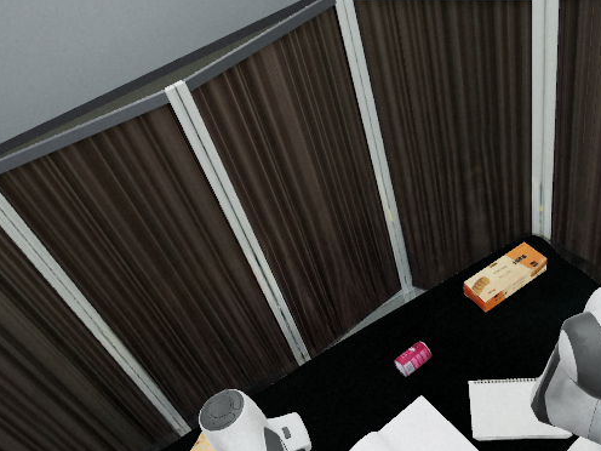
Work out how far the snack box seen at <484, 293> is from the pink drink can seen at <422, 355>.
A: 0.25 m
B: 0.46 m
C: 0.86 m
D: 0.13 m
A
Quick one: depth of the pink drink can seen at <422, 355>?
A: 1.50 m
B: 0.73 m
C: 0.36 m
A
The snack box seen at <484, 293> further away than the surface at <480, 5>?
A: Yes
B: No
A
